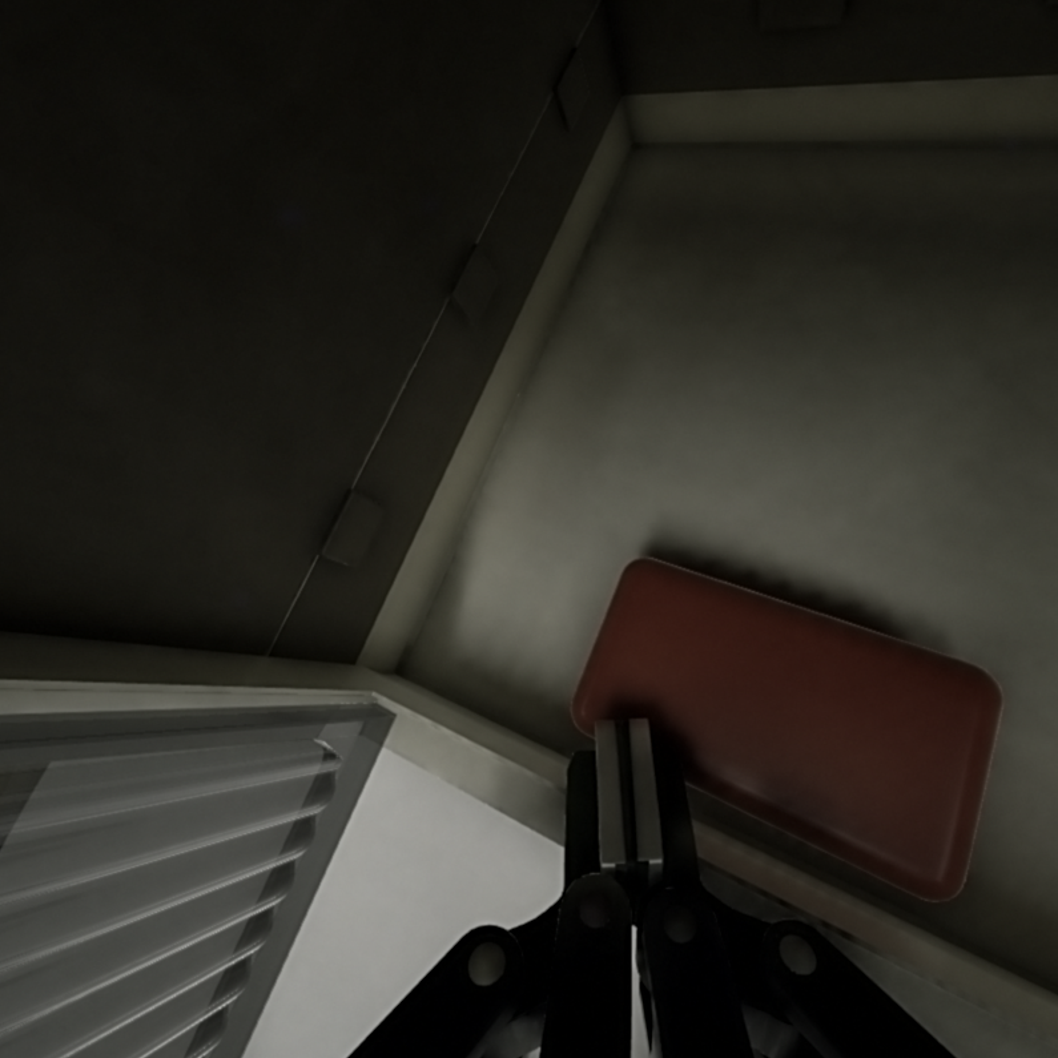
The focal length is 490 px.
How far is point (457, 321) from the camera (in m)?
0.173
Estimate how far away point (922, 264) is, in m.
0.187
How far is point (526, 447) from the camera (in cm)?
21.0
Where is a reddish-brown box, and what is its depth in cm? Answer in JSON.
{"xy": [815, 703], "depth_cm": 12.1}
